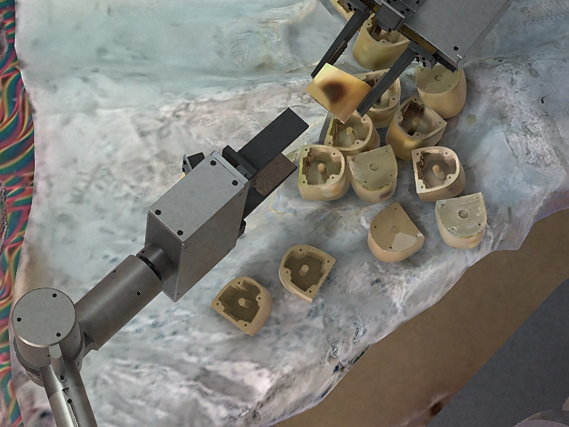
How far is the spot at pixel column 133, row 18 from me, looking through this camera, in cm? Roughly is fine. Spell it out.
one hundred seventy-two centimetres

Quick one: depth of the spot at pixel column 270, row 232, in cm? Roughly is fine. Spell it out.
one hundred sixty-three centimetres

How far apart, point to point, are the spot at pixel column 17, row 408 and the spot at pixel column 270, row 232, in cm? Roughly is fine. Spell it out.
thirty-one centimetres

